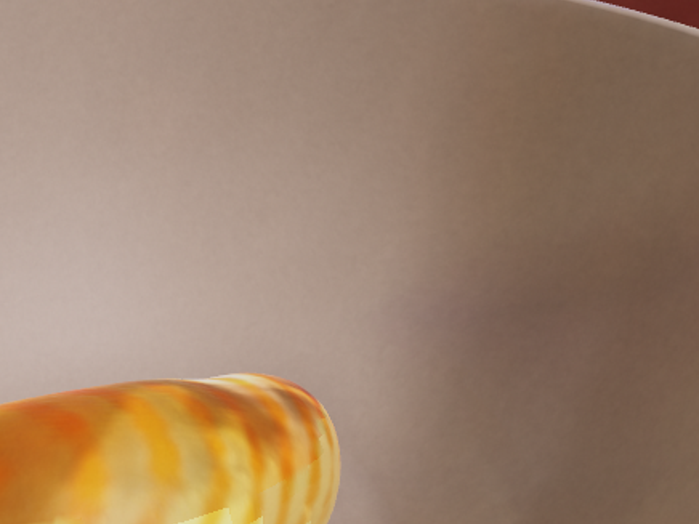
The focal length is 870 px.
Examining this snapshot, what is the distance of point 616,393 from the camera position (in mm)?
162

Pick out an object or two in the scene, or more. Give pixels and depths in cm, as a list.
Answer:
- orange yellow bread [80,489]: 10.8 cm

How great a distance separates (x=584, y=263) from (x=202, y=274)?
0.09m

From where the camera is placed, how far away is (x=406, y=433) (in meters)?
0.19

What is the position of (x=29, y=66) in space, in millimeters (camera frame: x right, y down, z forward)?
(-72, -44, 194)

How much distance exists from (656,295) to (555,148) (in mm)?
39

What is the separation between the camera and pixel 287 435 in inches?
5.42

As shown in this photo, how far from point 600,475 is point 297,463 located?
0.05m

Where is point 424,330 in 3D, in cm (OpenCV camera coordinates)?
(1.6, 1.6, 19.8)

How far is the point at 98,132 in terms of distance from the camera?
20.5 cm

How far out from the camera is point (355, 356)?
201mm

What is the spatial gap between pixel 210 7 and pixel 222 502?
0.417 ft

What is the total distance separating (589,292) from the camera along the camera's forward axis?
6.97 inches

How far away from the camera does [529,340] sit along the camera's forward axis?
183 millimetres

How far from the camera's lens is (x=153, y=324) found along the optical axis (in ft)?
0.67
